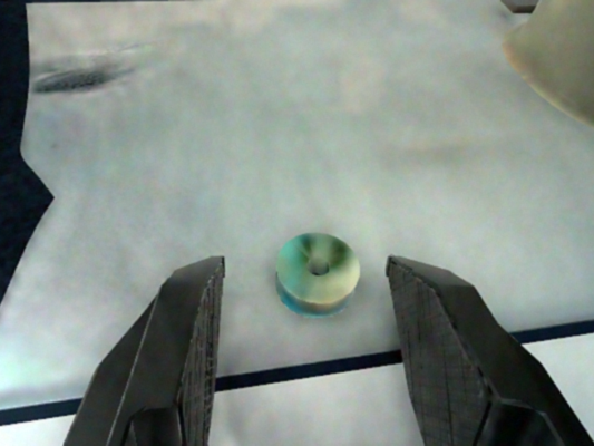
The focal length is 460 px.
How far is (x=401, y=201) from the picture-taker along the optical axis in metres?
0.139

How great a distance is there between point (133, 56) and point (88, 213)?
0.081 meters

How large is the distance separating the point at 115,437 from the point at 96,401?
1.4cm

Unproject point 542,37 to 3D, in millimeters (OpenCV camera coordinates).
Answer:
(98, -74, 184)

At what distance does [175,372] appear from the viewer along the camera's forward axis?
0.060 metres

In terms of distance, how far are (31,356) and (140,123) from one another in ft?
0.271

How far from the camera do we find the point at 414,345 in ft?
0.296

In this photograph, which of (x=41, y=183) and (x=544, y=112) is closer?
(x=41, y=183)

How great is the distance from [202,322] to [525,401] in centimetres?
4.8

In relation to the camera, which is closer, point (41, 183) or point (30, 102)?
point (41, 183)

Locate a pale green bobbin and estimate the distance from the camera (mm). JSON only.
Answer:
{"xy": [301, 282], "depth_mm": 109}

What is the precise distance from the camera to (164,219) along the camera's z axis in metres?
0.128

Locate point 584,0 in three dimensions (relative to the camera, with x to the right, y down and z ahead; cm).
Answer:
(10.1, -7.9, 16.2)

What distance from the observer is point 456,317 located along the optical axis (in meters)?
0.072

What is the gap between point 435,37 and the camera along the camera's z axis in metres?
0.205

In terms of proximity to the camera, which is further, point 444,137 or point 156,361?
point 444,137

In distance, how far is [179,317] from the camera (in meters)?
0.070

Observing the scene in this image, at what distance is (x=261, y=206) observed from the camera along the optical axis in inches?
5.27
